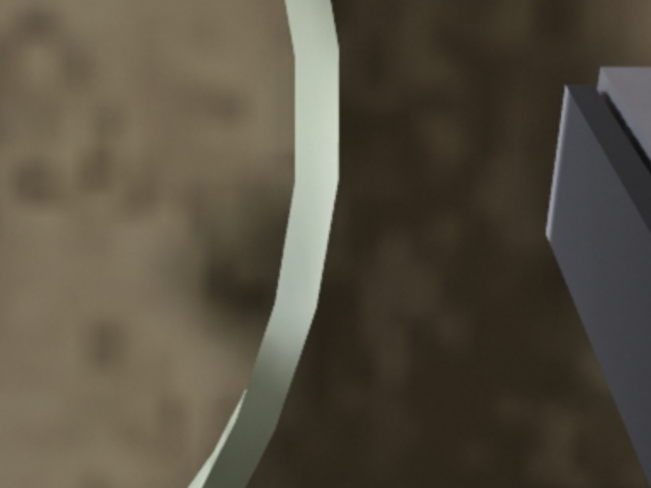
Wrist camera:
I'd like to know the distance between the spot at pixel x=604, y=188 and the spot at pixel x=568, y=116. Give it in mm. Answer in a sentence.

The distance of the spot at pixel x=604, y=188 from the spot at pixel x=568, y=116 is about 10 mm.

How much distance lies between the spot at pixel x=600, y=239 and the spot at pixel x=307, y=78, point to point (mm)? Answer in a sentence.

The vector from the spot at pixel x=600, y=239 to the spot at pixel x=307, y=78 has a length of 22 mm.

Find the depth of the spot at pixel x=621, y=321. Give it in mm. Answer in a sentence.

The spot at pixel x=621, y=321 is at a depth of 66 mm.

What's the depth of the spot at pixel x=568, y=116 in this frame (mm)? Answer in a sentence.

The spot at pixel x=568, y=116 is at a depth of 78 mm.

